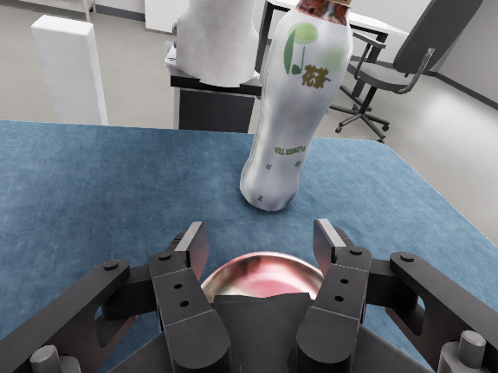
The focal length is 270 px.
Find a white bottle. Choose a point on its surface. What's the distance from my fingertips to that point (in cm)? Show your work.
Where the fingertips would meet: pixel (260, 237), depth ~ 15.4 cm
White bottle: pixel (274, 163), depth ~ 24.8 cm
Ahead = object depth - fingertip depth = 24.8 - 15.4 = 9.4 cm
Right of the fingertips ~ 1.1 cm
Down from the fingertips ~ -5.1 cm
Distance = sqrt(ahead**2 + right**2 + down**2) = sqrt(9.4**2 + 1.1**2 + (-5.1)**2) = 10.8 cm
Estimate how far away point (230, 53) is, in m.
0.467
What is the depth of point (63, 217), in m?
0.226
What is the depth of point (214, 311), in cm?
6.7
